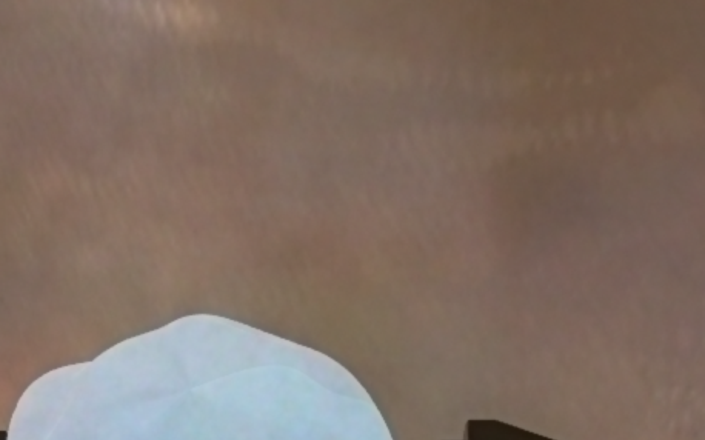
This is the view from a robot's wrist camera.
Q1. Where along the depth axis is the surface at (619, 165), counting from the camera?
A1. 156 mm

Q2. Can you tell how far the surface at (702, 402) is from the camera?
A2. 170 mm

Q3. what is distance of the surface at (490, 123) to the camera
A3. 156 mm

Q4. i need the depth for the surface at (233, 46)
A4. 156 mm

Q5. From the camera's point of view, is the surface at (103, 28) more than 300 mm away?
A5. no

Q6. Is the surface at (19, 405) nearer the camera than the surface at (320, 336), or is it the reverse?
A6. the surface at (19, 405)

